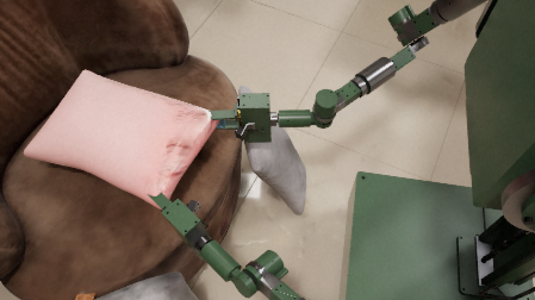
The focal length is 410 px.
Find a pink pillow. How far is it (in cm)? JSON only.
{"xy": [157, 152], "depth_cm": 89.8}
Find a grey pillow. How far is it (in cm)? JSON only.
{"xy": [282, 158], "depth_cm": 123.6}
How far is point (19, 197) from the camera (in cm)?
100.7
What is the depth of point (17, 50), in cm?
101.3
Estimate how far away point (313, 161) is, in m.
1.566
